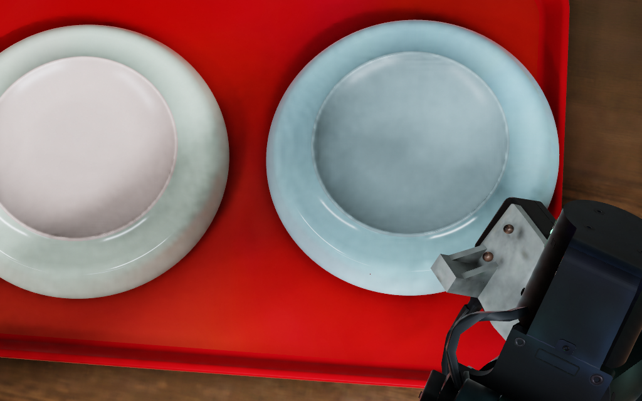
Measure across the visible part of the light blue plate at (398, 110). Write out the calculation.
Real size ≈ 18.0 cm
Edges: (295, 242), (519, 61)
Size in pixels = sqrt((519 - 295)^2 + (242 - 61)^2) = 288 px
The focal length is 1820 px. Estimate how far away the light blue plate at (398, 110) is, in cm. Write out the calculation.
Distance from the camera = focal length * real size / size in pixels = 1820 * 18.0 / 288 = 113.8 cm
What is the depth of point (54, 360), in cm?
109.9
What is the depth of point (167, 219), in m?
1.119
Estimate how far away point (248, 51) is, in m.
1.179
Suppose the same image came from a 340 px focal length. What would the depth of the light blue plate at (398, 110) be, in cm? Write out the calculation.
Distance from the camera = focal length * real size / size in pixels = 340 * 18.0 / 288 = 21.2 cm
